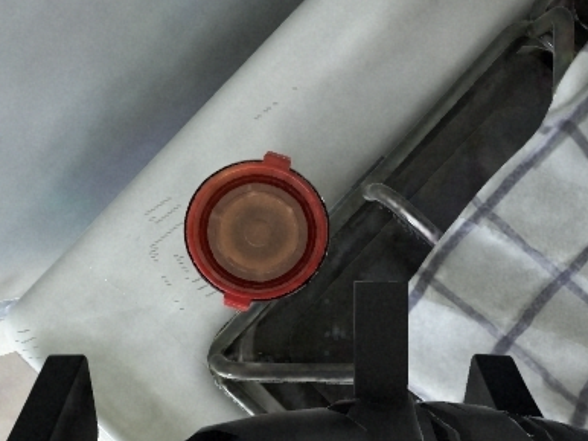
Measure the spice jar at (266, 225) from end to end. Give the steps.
Real size ≈ 3.9 cm
Edges: (192, 263), (322, 198)
Apparent size = sqrt((322 - 192)^2 + (263 - 198)^2) = 145 px
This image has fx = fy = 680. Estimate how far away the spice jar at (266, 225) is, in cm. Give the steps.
Distance = focal length * real size / apparent size = 680 * 3.9 / 145 = 18.3 cm
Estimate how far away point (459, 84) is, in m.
0.299
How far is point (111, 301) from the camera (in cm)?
29.9
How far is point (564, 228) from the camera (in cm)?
25.8
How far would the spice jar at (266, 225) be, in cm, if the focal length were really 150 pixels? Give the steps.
Distance = focal length * real size / apparent size = 150 * 3.9 / 145 = 4.0 cm
